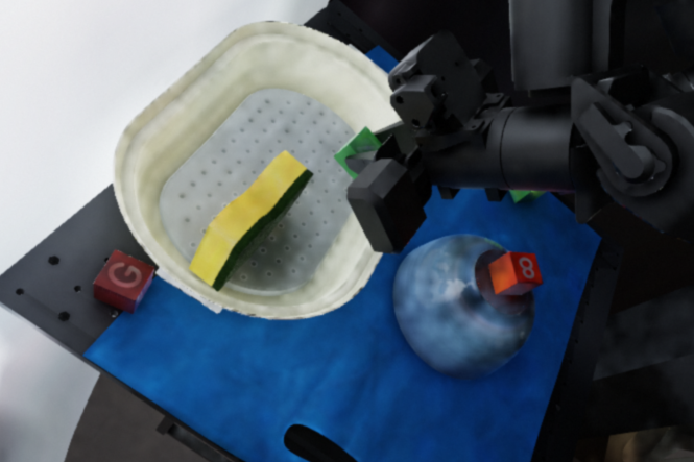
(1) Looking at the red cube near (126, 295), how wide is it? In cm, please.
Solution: 3.6
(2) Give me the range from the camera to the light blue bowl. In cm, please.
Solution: 44.8
